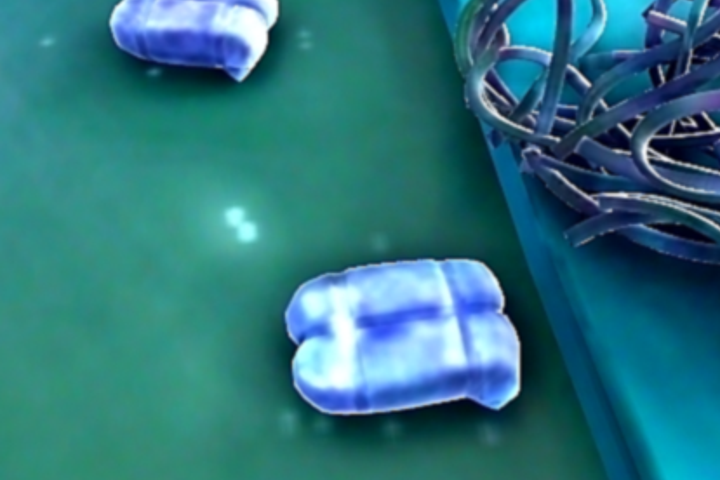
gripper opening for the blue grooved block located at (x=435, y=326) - 34 mm
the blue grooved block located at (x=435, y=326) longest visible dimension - 49 mm
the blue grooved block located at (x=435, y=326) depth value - 141 mm
